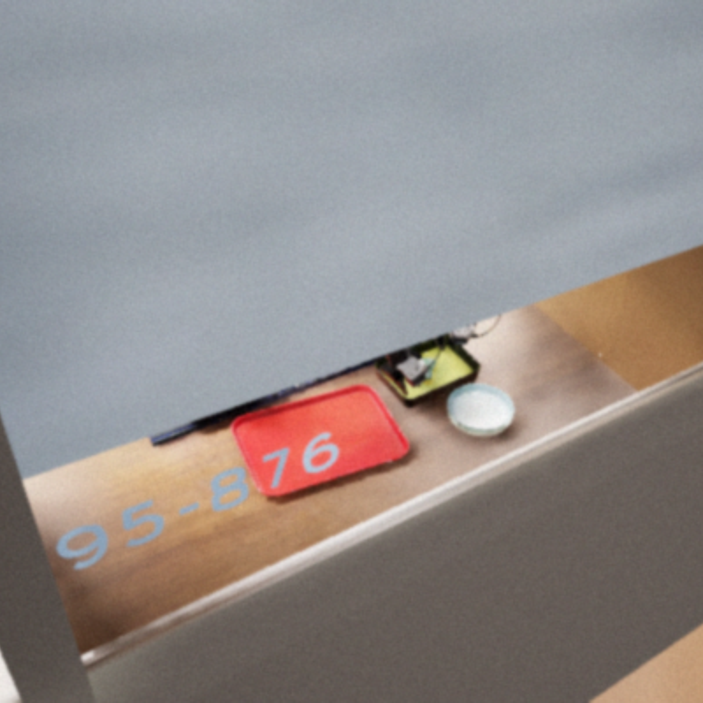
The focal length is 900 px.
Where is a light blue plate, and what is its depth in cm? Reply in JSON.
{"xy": [484, 405], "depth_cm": 250.4}
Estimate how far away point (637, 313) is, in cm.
254.2
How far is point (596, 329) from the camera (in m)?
2.705
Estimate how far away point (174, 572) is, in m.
2.022
